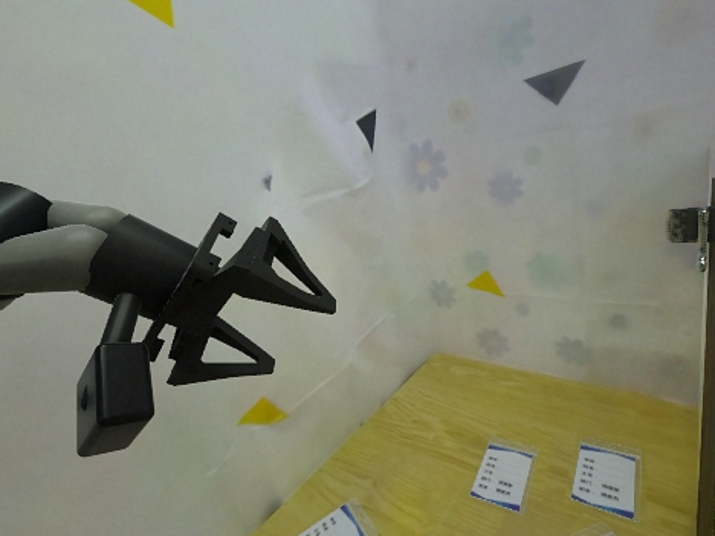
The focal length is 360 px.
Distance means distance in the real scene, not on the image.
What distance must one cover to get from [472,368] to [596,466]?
1.002 ft

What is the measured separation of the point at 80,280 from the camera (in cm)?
20.8

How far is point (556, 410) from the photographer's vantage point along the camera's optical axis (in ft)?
1.986

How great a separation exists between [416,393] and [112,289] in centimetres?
64.9

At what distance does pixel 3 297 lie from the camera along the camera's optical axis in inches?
8.72

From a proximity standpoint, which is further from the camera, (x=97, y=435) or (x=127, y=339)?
(x=127, y=339)

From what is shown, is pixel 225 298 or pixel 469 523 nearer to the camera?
pixel 225 298

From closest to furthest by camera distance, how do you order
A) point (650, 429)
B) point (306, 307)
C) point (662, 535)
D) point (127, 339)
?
point (127, 339), point (306, 307), point (662, 535), point (650, 429)

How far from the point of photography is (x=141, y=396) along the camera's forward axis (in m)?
0.172

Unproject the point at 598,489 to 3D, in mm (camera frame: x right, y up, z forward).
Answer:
(322, -296, 458)

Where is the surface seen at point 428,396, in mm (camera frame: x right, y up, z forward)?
(149, -267, 728)

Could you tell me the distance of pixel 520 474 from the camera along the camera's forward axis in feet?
1.669

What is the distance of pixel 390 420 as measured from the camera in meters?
0.690

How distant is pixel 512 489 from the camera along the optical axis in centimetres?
49.0

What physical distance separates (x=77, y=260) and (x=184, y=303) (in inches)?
2.33

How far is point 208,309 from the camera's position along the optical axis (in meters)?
0.223

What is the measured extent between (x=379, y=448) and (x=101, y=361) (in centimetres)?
56.1
